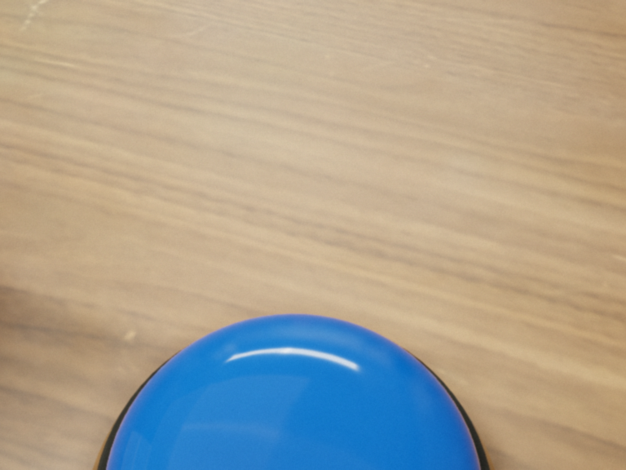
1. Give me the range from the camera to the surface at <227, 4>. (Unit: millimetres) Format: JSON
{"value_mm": 288}
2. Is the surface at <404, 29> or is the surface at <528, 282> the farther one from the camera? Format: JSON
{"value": "surface at <404, 29>"}
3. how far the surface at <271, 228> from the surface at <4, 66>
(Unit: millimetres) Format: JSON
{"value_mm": 113}
